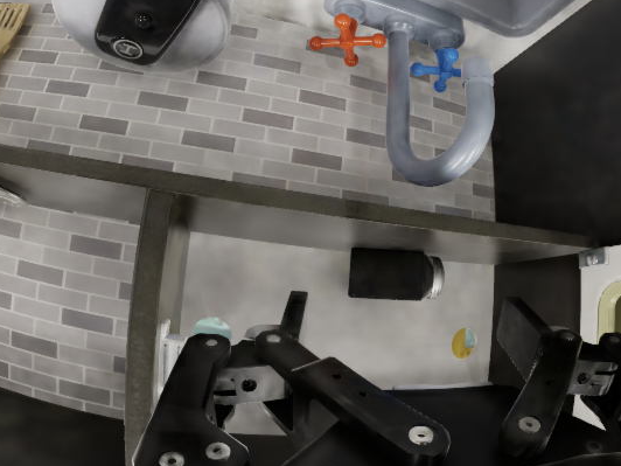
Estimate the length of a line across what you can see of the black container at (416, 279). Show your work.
Physical span ≈ 3.5 cm
Edge pixels: (395, 300), (398, 249)
Span in pixels = √((398 - 395)² + (300 - 249)²) = 51 px
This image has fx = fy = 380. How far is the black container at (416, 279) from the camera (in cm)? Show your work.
Distance from the camera = focal length · physical span / span in pixels = 380 · 3.5 / 51 = 26.1 cm
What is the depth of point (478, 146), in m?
0.205
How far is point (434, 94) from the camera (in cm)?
36.9
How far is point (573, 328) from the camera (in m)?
0.234
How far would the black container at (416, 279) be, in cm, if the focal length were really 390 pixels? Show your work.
Distance from the camera = focal length · physical span / span in pixels = 390 · 3.5 / 51 = 26.8 cm
